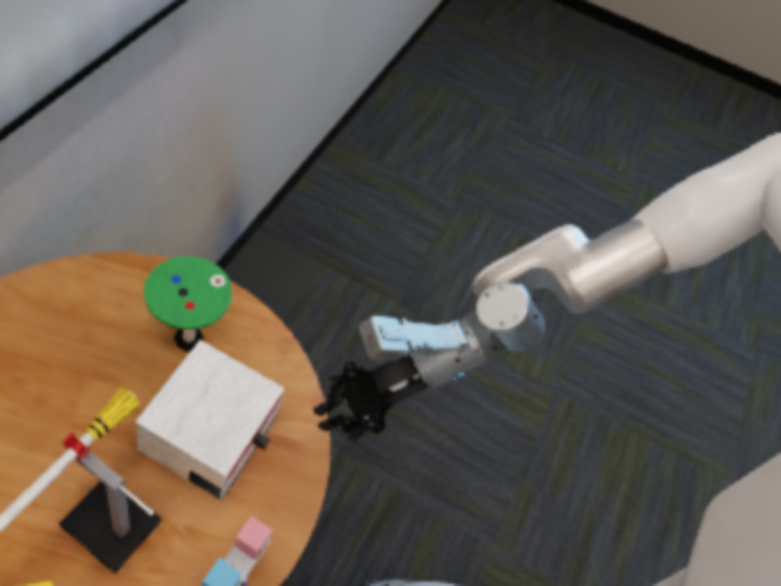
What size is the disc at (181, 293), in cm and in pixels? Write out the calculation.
Real span ≈ 11.7 cm
Edge pixels: (144, 293), (230, 293)
Span in the image = 230 - 144 = 86 px
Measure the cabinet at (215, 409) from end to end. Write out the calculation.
Real span ≈ 16.2 cm
Edge pixels: (177, 473), (244, 364)
Span in the image = √((244 - 177)² + (473 - 364)²) = 128 px
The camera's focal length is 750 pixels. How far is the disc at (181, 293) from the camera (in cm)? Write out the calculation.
Distance = focal length × real span / span in the image = 750 × 11.7 / 86 = 102.0 cm
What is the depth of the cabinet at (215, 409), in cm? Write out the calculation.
Distance = focal length × real span / span in the image = 750 × 16.2 / 128 = 94.9 cm
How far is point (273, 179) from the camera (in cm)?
217.4
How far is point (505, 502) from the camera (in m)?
1.84
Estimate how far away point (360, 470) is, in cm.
182.9
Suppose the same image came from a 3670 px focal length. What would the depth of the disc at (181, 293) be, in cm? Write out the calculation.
Distance = focal length × real span / span in the image = 3670 × 11.7 / 86 = 499.3 cm
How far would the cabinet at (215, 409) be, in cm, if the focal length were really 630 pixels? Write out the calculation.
Distance = focal length × real span / span in the image = 630 × 16.2 / 128 = 79.7 cm
